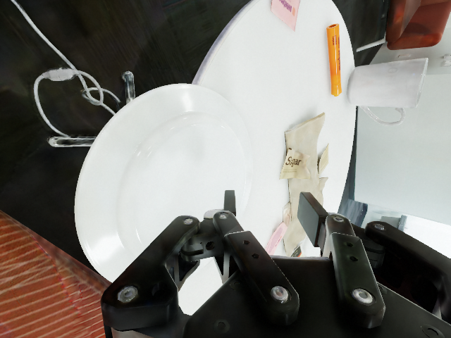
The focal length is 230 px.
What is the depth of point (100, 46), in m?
0.78
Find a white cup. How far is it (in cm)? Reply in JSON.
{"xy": [361, 89], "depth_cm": 46.4}
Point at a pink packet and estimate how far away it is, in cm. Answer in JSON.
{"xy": [275, 234], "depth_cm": 36.1}
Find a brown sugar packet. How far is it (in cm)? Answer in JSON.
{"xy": [293, 158], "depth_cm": 34.5}
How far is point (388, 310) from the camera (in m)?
0.07
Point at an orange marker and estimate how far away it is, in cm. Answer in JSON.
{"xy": [335, 70], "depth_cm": 38.8}
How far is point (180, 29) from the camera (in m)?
0.99
